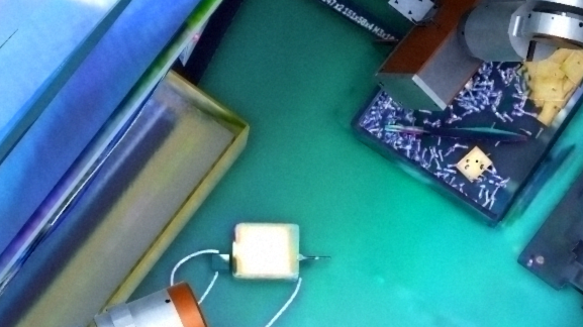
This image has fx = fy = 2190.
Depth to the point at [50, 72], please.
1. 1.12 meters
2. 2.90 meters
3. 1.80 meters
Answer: 3. 1.80 meters
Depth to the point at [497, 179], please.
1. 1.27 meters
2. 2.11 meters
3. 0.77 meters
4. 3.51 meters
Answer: 2. 2.11 meters
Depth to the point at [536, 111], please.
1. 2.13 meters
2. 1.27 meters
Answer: 1. 2.13 meters
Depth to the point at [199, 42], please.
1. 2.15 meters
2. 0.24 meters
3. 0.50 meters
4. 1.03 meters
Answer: 1. 2.15 meters
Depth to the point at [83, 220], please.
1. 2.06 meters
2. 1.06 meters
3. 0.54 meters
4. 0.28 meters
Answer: 1. 2.06 meters
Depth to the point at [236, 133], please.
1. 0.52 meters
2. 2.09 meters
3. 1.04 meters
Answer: 2. 2.09 meters
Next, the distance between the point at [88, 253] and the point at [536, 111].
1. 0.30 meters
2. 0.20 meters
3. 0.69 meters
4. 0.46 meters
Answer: 4. 0.46 meters
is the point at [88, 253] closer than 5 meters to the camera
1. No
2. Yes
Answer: 2. Yes
